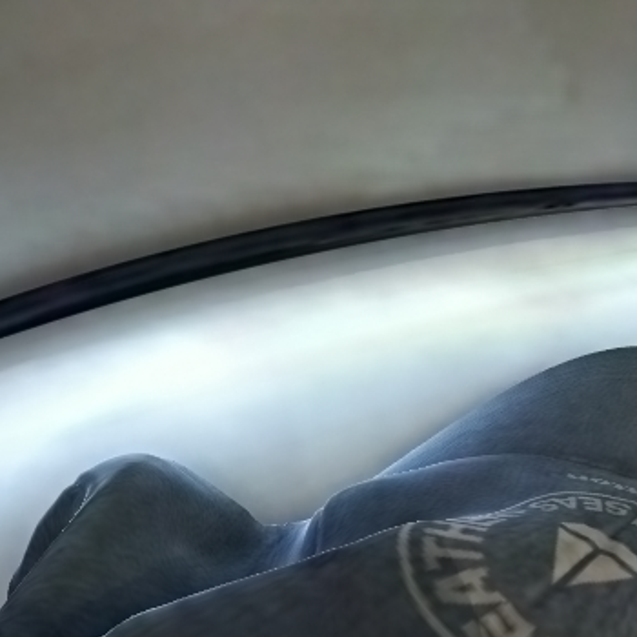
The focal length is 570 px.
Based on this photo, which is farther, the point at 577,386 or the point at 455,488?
the point at 577,386

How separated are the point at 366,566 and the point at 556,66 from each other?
280 mm

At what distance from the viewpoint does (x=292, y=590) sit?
0.07 meters

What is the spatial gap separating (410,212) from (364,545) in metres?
0.21

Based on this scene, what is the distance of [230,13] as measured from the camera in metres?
0.21

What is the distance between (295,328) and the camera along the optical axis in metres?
0.27

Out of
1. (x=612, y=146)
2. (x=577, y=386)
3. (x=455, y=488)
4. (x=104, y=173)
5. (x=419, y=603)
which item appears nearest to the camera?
(x=419, y=603)

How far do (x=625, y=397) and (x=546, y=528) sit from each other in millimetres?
89

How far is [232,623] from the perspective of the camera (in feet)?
0.22

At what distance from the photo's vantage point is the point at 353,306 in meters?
0.29

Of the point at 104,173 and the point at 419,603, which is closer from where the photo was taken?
the point at 419,603

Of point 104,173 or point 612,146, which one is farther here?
point 612,146

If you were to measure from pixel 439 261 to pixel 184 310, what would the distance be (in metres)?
0.15

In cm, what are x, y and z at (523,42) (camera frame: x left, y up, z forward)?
(-9.5, 14.2, 25.2)

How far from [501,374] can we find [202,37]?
0.19 meters

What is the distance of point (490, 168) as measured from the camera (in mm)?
282

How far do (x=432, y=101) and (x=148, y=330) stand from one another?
178mm

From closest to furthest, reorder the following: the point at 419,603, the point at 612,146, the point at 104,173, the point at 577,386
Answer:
the point at 419,603
the point at 577,386
the point at 104,173
the point at 612,146

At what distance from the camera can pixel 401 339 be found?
0.841ft

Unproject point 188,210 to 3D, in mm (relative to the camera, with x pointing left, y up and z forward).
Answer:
(57, 48, 243)

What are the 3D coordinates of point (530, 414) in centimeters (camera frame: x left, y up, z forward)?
(-6.4, -2.8, 16.1)

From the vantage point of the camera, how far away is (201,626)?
0.216 feet

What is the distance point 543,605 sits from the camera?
6.8 cm
